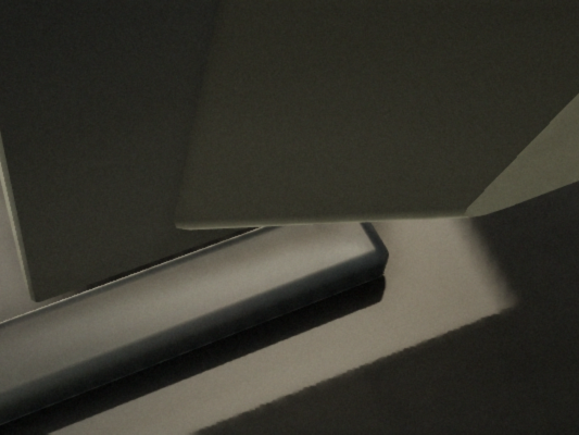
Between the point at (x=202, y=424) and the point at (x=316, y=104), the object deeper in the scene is the point at (x=202, y=424).
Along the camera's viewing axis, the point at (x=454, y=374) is 395 mm out.
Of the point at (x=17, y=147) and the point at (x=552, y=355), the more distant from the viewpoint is the point at (x=552, y=355).
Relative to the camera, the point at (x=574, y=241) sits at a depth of 429 mm.
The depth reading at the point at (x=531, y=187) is 302 mm.
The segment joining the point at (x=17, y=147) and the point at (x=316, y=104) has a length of 62 mm.
